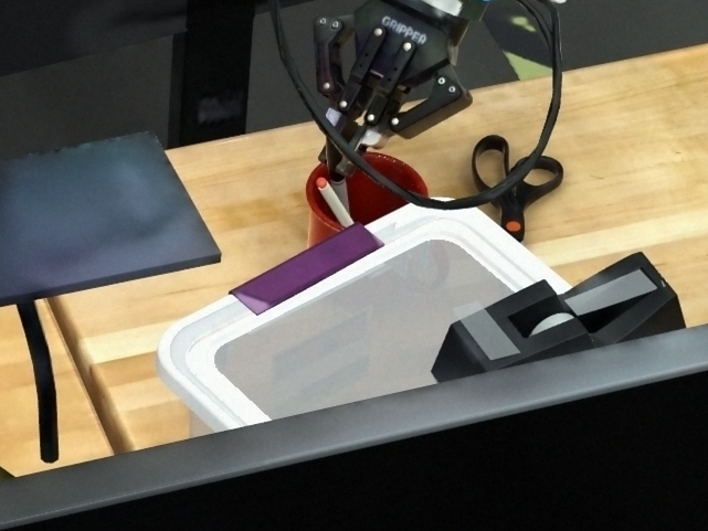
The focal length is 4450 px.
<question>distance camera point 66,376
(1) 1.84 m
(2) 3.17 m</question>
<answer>2</answer>
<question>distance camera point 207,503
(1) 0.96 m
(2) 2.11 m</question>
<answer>2</answer>
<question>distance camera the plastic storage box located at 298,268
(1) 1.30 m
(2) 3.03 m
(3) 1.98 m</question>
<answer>2</answer>
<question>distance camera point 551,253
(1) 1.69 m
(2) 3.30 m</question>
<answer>2</answer>
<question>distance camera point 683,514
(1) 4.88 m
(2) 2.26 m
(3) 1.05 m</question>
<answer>2</answer>
